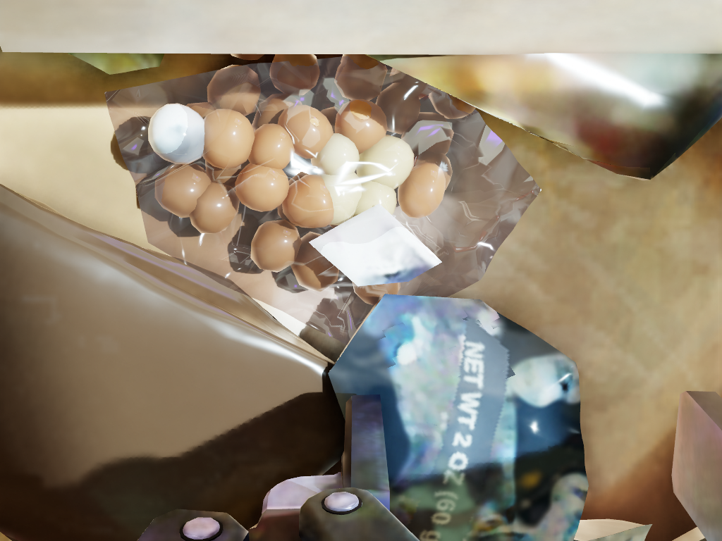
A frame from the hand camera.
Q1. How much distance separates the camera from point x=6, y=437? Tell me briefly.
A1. Point x=6, y=437 has a depth from the camera of 15.8 cm.

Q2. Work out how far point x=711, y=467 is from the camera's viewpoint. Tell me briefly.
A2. Point x=711, y=467 has a depth from the camera of 14.8 cm.

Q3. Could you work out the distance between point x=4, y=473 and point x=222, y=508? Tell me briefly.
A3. A straight line from point x=4, y=473 to point x=222, y=508 would be 4.1 cm long.

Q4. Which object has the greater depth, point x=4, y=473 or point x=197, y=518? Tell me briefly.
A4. Of point x=4, y=473 and point x=197, y=518, the camera is farther from point x=4, y=473.

